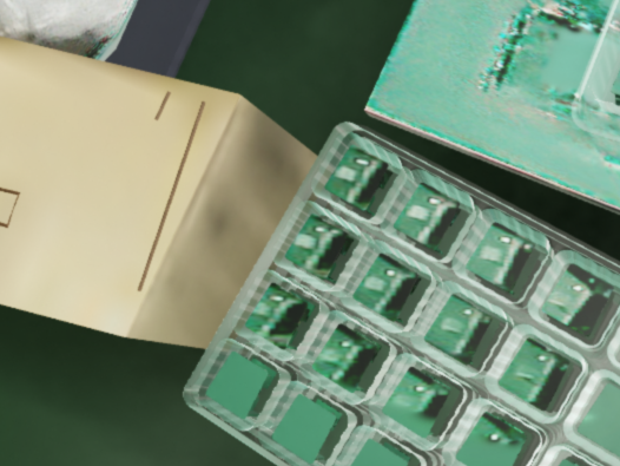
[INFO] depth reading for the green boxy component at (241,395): 123.1 cm
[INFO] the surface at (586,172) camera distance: 113.3 cm
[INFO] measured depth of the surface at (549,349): 114.5 cm
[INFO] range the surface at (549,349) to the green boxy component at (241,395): 34.1 cm
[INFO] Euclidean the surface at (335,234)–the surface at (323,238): 1.4 cm
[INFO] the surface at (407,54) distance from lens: 120.7 cm
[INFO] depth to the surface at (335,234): 122.9 cm
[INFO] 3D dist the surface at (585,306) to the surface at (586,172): 13.7 cm
